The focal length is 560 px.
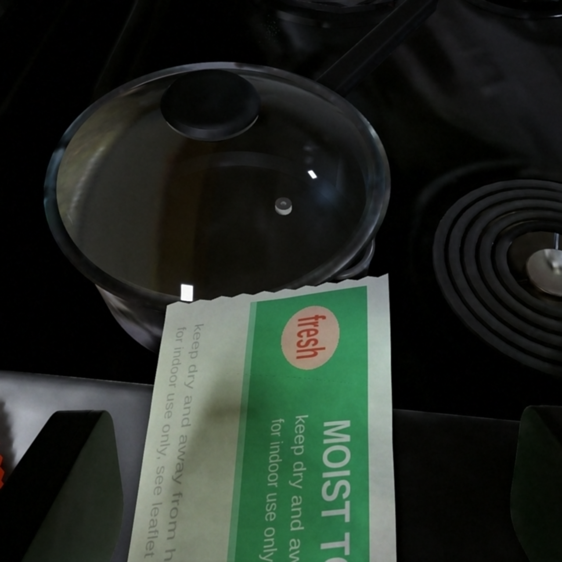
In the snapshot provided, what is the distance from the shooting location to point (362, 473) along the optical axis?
10.5 centimetres

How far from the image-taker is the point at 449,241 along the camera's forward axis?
42.1 cm

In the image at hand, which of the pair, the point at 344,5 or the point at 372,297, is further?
the point at 344,5

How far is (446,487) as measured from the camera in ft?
0.349

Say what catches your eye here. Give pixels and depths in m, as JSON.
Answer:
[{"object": "cookware", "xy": [162, 174], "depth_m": 0.295}, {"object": "pot", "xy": [392, 24], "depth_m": 0.434}]

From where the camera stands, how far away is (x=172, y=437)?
0.109m

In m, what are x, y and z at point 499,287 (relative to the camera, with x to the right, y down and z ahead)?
(0.155, 0.005, 0.396)

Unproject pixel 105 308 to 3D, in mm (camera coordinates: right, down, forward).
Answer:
(-125, 19, 397)

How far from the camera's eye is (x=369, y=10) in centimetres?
60.1

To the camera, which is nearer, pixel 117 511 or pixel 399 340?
pixel 117 511

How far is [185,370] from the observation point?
11.7cm

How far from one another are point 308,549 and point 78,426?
4.8 centimetres

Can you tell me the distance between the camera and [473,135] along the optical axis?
0.501 metres

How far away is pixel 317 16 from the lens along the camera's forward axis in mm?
606

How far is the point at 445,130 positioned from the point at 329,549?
46.8cm

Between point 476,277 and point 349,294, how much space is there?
0.300 m

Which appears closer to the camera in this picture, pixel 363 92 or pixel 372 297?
pixel 372 297

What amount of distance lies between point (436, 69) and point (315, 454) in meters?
0.532
